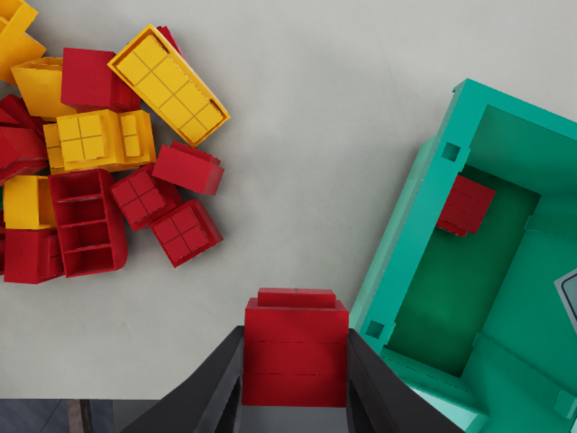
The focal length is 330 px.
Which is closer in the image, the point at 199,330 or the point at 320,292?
the point at 320,292

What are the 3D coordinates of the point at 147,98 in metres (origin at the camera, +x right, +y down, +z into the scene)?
(-0.082, -0.068, 0.188)

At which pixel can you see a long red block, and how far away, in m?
(89,207), 0.218 m

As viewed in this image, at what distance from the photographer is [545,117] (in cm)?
14.1

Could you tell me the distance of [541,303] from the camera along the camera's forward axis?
186 millimetres

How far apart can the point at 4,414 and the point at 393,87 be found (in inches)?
57.84

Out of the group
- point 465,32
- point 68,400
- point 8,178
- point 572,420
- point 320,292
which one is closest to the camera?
point 320,292

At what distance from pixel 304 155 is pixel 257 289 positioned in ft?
0.318

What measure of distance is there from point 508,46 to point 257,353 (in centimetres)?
24.7

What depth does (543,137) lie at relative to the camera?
15.0 centimetres

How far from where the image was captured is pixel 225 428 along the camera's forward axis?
0.285 ft

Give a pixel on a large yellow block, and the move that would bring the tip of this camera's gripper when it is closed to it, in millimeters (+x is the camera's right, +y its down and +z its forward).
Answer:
[167,86], offset (-71, -115, 77)

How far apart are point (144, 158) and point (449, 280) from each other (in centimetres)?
21.3

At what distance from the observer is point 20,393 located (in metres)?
0.231

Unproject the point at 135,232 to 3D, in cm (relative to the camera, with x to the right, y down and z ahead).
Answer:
(-10.5, 1.1, 22.5)

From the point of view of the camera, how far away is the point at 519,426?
170mm

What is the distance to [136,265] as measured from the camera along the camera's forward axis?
0.226 m

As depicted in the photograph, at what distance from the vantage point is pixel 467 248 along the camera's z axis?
21.8 centimetres

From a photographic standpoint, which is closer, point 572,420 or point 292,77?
point 572,420

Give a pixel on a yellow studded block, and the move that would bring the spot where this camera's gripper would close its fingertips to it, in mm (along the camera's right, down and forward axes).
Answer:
(112, 151), offset (-106, -80, 85)
